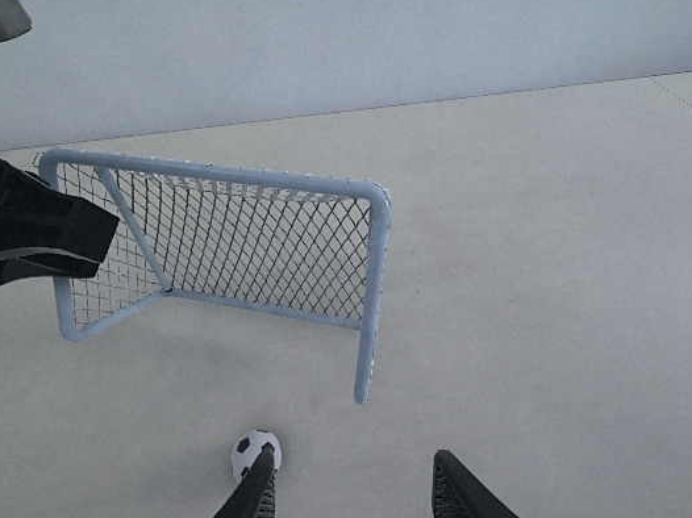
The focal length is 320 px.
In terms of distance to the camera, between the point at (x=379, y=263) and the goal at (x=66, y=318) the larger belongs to the goal at (x=66, y=318).
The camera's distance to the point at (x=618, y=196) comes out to 40.9 cm.
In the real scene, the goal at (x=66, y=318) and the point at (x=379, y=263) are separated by 19.7 cm, point to point.
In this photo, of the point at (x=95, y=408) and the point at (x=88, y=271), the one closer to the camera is the point at (x=88, y=271).
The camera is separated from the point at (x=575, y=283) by 33.5 cm.
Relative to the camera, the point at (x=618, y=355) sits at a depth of 29.3 cm.
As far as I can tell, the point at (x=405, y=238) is 36.4 cm from the camera.
